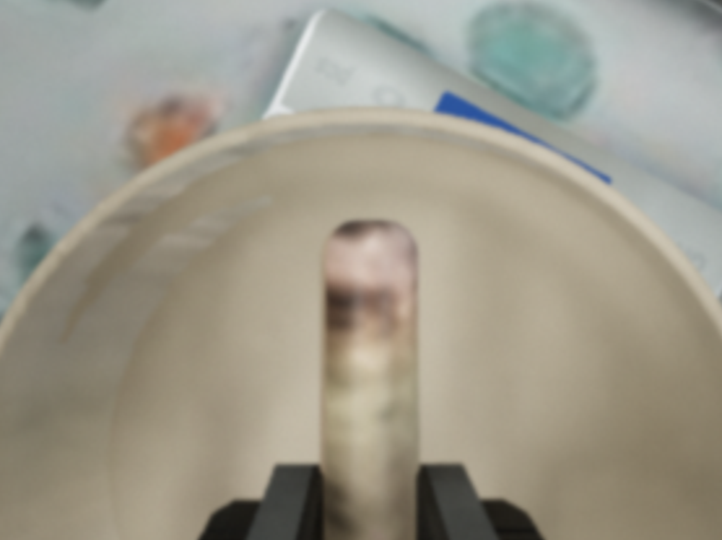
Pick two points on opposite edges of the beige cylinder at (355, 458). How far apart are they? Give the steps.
True size ≈ 1.3 cm
Edges: (320, 458), (420, 458)
Size in pixels = 420 - 320 = 100 px
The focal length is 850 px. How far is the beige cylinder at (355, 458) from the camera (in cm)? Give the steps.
Distance from the camera = focal length · true size / size in pixels = 850 · 1.3 / 100 = 11.1 cm
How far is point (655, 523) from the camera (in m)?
0.144
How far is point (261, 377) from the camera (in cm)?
16.7
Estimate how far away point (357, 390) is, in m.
0.104
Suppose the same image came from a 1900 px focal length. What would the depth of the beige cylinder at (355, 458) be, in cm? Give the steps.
Distance from the camera = focal length · true size / size in pixels = 1900 · 1.3 / 100 = 24.7 cm
